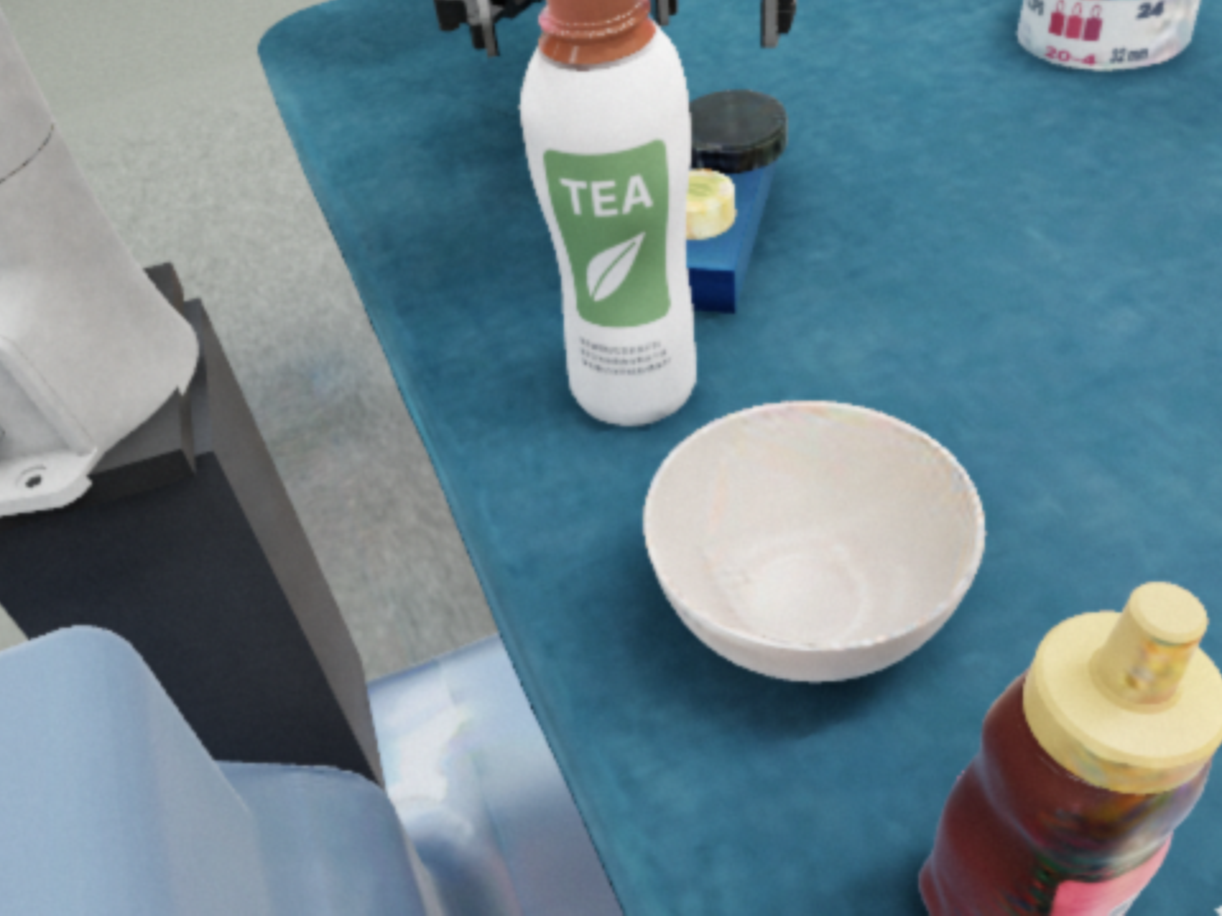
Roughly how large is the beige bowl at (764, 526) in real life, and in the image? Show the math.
Real size ≈ 12.0 cm
Edge pixels: (646, 540), (984, 540)
Size in pixels = 984 − 646 = 338 px
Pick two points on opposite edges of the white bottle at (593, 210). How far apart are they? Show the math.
Real size ≈ 5.9 cm
Edge pixels: (543, 212), (685, 209)
Size in pixels = √((685 − 543)² + (212 − 209)²) = 142 px
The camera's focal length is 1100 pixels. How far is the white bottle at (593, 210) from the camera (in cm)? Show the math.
Depth = focal length × real size / size in pixels = 1100 × 5.9 / 142 = 45.7 cm
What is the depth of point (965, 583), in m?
0.371
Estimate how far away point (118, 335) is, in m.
0.539
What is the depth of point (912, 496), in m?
0.433
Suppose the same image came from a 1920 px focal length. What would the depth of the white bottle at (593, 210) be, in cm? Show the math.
Depth = focal length × real size / size in pixels = 1920 × 5.9 / 142 = 79.8 cm
